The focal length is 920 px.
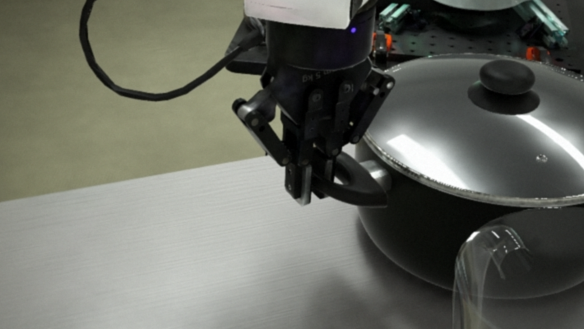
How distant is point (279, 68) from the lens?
24.63 inches

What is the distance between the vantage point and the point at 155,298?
0.742 meters

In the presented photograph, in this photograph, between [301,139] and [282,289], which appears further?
[282,289]

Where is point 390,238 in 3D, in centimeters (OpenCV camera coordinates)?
(8.1, 6.2, 75.8)

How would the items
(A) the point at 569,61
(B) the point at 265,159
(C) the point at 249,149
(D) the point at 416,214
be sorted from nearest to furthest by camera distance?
1. (D) the point at 416,214
2. (B) the point at 265,159
3. (A) the point at 569,61
4. (C) the point at 249,149

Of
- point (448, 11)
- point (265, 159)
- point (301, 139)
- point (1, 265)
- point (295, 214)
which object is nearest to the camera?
point (301, 139)

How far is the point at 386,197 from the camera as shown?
2.298ft

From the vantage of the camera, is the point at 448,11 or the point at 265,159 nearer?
the point at 265,159

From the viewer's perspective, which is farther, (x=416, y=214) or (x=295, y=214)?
(x=295, y=214)

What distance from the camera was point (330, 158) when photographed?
0.694 meters

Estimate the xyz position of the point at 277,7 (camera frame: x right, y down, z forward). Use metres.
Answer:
(-0.008, -0.092, 0.540)

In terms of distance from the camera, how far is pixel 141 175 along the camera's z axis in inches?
99.95

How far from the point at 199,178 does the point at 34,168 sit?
1.777 metres

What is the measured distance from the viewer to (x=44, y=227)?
818mm

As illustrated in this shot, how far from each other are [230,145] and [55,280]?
1.936m

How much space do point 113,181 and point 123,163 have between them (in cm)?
9.4

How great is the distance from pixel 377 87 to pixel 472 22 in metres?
0.663

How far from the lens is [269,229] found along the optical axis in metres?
0.825

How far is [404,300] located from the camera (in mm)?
749

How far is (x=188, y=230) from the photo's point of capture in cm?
82.0

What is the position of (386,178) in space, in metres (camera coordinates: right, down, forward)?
(0.075, 0.011, 0.727)

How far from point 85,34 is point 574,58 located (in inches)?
30.73

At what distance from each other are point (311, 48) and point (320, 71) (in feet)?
0.127
